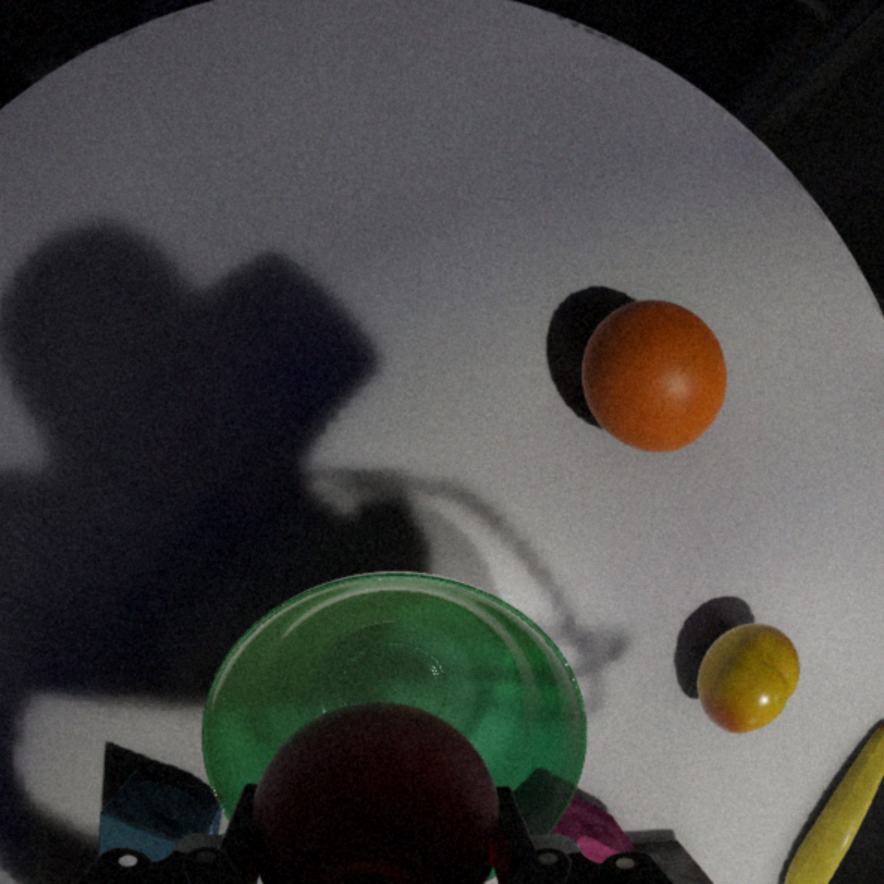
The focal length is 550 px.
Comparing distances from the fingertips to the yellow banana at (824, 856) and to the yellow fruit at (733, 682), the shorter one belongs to the yellow fruit.
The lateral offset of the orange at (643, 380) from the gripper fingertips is 0.111m to the right.
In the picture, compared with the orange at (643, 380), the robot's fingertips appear lower.
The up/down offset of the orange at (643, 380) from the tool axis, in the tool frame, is 0.143m up.
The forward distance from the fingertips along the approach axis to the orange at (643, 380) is 0.051m.
